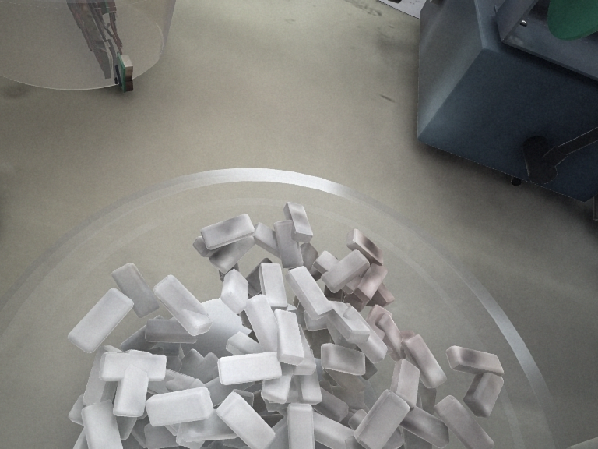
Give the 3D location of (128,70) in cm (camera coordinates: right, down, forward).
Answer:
(-8.5, -7.6, 18.0)

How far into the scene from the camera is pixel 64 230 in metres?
0.14

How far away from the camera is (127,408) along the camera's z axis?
77 millimetres

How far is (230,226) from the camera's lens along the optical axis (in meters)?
0.10

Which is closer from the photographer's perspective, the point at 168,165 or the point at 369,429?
the point at 369,429

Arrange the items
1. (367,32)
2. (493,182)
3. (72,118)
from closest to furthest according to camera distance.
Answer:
1. (72,118)
2. (493,182)
3. (367,32)

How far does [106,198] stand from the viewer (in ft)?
0.50

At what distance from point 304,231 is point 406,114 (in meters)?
0.18

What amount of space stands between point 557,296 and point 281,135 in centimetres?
16.4

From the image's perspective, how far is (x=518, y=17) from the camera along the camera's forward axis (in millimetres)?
177

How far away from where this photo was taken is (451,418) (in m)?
0.09

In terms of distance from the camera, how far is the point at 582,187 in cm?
23.2

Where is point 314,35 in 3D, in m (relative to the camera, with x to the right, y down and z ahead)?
(0.011, -0.141, 0.280)

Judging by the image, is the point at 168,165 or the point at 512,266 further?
the point at 512,266

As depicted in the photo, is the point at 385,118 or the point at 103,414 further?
the point at 385,118

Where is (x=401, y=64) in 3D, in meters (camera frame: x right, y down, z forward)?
(0.077, -0.122, 0.291)

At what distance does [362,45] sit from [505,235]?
0.18 m

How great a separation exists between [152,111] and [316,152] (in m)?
0.09

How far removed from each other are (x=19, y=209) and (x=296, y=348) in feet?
0.41

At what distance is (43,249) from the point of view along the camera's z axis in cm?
13.3

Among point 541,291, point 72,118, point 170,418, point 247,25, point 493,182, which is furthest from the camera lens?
point 247,25

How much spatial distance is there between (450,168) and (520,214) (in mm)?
47

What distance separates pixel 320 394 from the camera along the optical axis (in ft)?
0.31
